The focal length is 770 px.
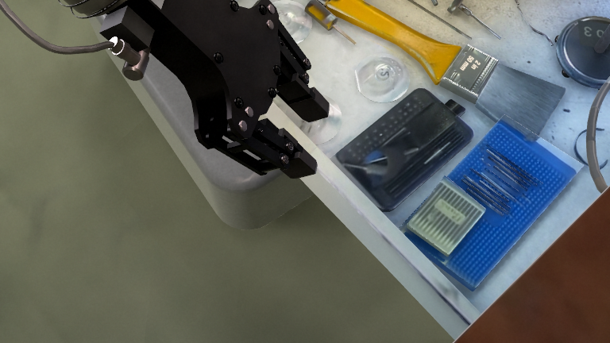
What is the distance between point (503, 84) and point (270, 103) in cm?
33.4

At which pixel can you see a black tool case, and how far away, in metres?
(400, 143), 0.658 metres

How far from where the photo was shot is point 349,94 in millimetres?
683

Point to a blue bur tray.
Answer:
(542,166)

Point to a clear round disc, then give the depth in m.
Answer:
(388,85), 0.680 m

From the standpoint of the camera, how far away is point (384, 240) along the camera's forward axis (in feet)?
1.98

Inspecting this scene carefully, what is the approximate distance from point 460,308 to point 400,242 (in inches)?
2.63

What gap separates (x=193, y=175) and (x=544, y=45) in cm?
68.2

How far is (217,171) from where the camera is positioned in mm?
1085

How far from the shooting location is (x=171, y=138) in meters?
1.21

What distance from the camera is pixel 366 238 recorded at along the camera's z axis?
643 millimetres

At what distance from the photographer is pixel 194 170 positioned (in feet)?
3.87

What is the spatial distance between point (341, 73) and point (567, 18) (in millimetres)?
217

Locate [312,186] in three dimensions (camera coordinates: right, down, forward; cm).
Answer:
(0.7, 1.3, 67.0)

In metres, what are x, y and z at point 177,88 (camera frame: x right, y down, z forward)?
(-0.187, -0.122, 1.132)

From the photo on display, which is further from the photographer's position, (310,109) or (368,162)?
(368,162)

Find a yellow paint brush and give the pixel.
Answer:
(523,88)

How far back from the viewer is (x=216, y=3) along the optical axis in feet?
1.26

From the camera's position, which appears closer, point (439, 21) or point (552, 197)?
point (552, 197)

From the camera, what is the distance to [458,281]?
62.0 centimetres

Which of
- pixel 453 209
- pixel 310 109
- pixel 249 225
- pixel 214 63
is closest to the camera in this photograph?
pixel 214 63
